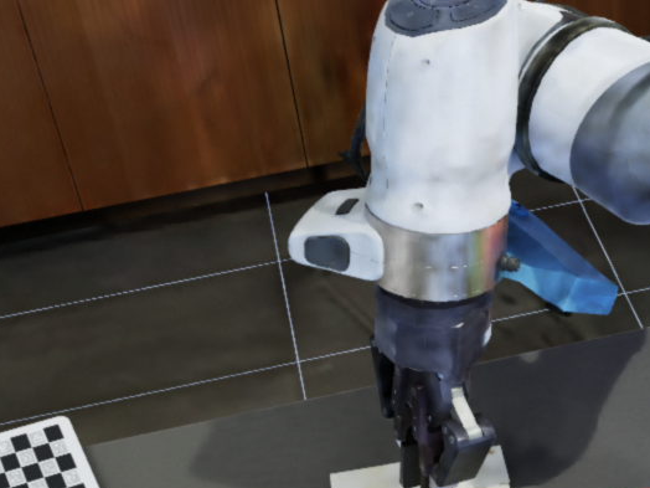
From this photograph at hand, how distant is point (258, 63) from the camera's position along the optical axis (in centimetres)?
276.7

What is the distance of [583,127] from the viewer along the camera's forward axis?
2.653 feet

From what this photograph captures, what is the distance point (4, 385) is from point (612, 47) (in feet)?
6.58

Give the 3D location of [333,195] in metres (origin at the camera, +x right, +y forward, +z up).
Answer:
(0.006, 0.926, 0.031)

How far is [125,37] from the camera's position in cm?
270.2

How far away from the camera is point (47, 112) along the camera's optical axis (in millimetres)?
2770

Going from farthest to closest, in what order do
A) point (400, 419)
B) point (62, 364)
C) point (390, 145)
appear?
point (62, 364), point (400, 419), point (390, 145)

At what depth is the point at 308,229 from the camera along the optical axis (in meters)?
0.89

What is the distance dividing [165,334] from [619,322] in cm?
83.0

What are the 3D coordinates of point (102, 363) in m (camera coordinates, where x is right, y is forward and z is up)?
(-0.399, 2.661, -0.216)

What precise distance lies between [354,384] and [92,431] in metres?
0.45

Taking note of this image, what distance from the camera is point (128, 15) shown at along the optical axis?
8.784ft

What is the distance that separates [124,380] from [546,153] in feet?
6.09

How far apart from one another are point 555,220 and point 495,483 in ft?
5.94

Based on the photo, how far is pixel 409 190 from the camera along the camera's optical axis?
2.727ft

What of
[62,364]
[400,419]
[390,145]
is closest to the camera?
[390,145]

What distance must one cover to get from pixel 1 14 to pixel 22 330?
1.909 feet

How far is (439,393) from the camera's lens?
89.8cm

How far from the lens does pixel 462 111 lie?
799mm

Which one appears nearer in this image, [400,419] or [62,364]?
[400,419]

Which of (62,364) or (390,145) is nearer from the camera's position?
(390,145)

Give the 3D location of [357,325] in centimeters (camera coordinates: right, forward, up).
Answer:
(6.0, 263.5, -14.9)
